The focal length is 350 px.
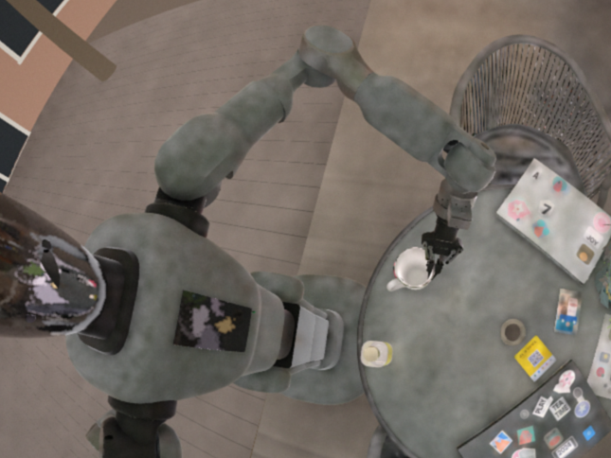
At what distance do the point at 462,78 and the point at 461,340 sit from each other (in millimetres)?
833

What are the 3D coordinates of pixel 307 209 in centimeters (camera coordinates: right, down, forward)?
(1.0, -10.7, 191.5)

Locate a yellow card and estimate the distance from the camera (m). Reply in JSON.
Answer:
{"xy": [539, 354], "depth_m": 0.690}

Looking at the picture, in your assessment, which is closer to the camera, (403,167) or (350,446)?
(350,446)

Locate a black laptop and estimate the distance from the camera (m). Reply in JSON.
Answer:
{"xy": [551, 413], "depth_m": 0.608}

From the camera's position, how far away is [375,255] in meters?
1.69

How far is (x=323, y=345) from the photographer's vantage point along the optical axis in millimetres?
1239

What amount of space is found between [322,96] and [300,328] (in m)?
1.74

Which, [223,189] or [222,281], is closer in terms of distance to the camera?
[222,281]

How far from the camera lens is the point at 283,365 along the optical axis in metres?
0.77

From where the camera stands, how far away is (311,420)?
1.52 meters

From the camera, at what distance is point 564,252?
731mm

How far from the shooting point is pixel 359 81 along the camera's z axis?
593mm

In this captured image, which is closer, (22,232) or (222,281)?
(22,232)

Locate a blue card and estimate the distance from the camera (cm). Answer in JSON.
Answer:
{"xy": [566, 324], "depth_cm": 68.6}

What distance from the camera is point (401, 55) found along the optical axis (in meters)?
2.07

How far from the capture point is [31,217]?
0.793ft

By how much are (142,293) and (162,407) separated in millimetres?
163

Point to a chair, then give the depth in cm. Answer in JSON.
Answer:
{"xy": [510, 167], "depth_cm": 117.7}

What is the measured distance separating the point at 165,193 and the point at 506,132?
130.9cm

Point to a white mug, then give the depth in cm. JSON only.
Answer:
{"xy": [413, 266], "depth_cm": 85.3}

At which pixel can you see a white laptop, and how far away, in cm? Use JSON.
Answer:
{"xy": [573, 218], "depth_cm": 74.6}

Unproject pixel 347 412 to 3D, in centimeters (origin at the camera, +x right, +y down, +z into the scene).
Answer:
(19.0, 86.2, 147.8)
